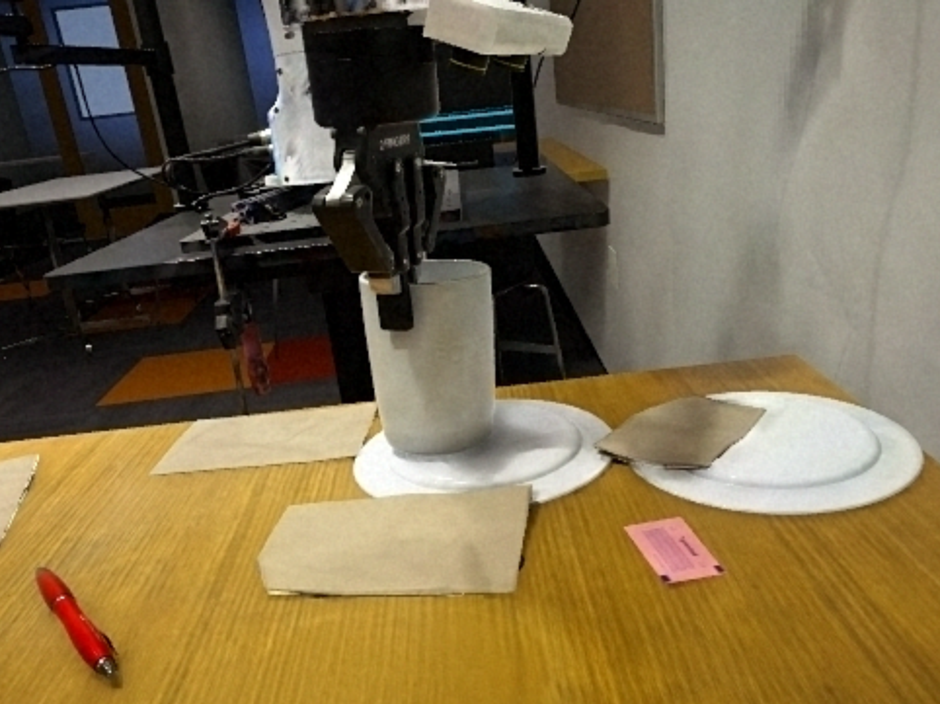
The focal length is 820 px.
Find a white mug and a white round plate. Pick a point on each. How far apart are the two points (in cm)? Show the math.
White mug: at (455, 369), depth ≈ 53.9 cm
White round plate: at (558, 445), depth ≈ 56.5 cm
Difference across the image ≈ 8.7 cm
Depth difference = 56.5 - 53.9 = 2.6 cm
Distance = sqrt(difference across the image^2 + depth difference^2) = sqrt(8.7^2 + 2.6^2) = 9.1 cm
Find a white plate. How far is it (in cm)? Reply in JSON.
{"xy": [814, 465], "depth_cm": 50.2}
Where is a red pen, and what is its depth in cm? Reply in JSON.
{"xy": [73, 617], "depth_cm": 42.7}
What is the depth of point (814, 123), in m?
1.013
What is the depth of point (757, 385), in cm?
66.2
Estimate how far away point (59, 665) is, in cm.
41.0
